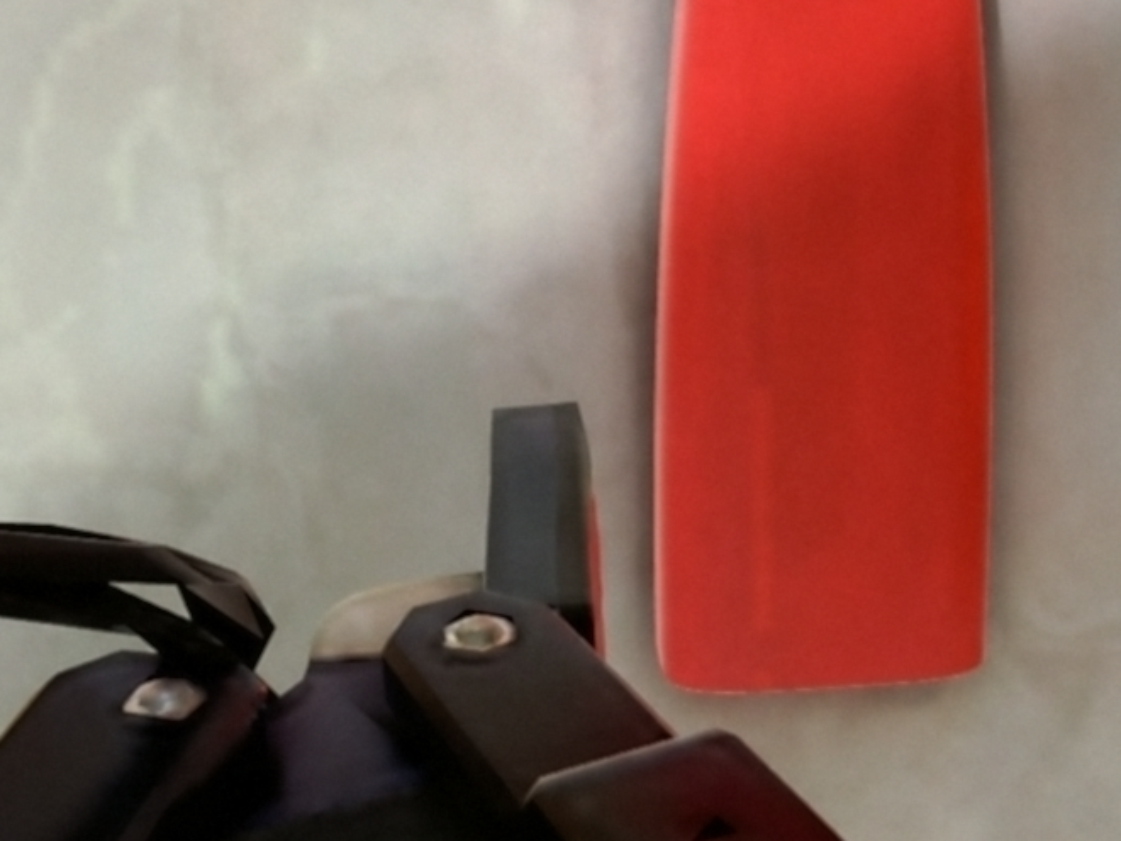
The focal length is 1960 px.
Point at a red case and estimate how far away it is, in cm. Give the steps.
Pixel: (794, 467)
Endpoints: (660, 262), (992, 262)
Size in the image = 992 - 660 = 332 px
Real size ≈ 4.0 cm
Distance = focal length × real size / size in the image = 1960 × 4.0 / 332 = 23.6 cm
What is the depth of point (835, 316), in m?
0.232
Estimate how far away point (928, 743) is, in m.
0.277
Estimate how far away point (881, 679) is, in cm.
24.8
